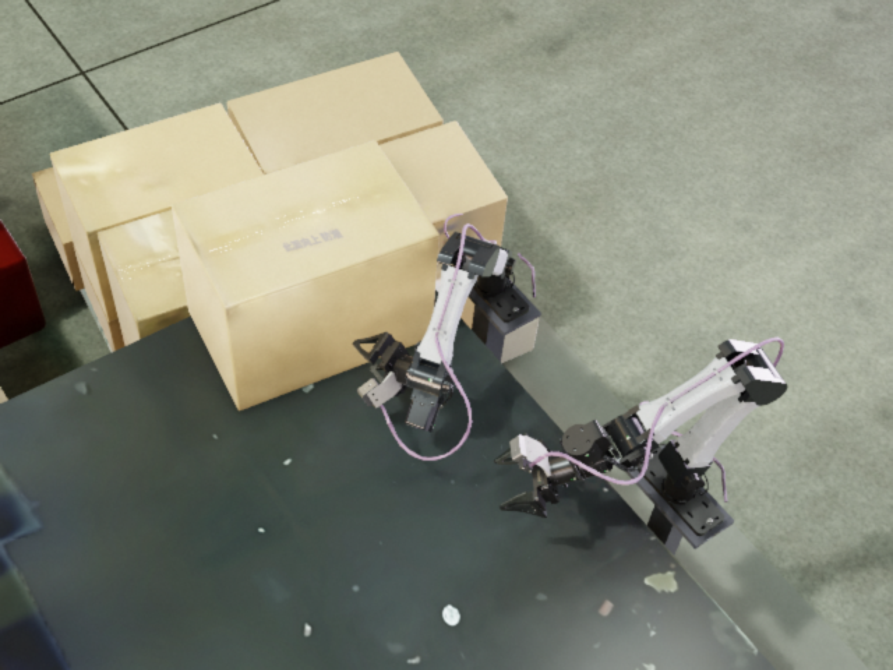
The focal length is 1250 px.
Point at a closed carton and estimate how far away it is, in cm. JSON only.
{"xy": [334, 232], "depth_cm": 241.5}
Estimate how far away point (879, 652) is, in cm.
310.5
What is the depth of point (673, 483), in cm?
234.8
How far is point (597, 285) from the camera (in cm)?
378.5
